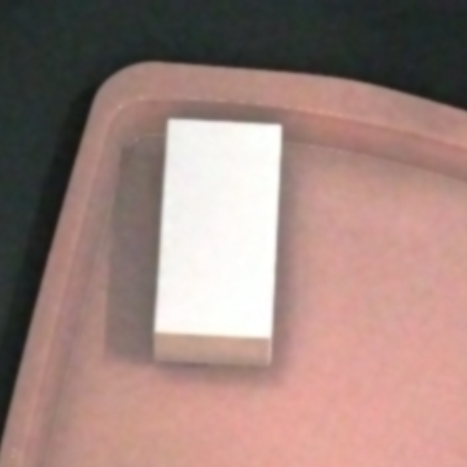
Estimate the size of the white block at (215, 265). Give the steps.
Real size ≈ 7.2 cm
Edges: (211, 364), (223, 120)
Apparent size = √((223 − 211)² + (364 − 120)²) = 244 px
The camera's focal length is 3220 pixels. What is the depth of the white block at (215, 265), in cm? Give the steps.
Distance from the camera = focal length × real size ÷ apparent size = 3220 × 7.2 ÷ 244 = 95.0 cm
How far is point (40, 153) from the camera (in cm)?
96.6
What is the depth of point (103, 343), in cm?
93.9
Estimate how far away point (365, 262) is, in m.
0.953
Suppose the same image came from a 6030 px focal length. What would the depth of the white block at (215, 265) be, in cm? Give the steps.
Distance from the camera = focal length × real size ÷ apparent size = 6030 × 7.2 ÷ 244 = 177.9 cm
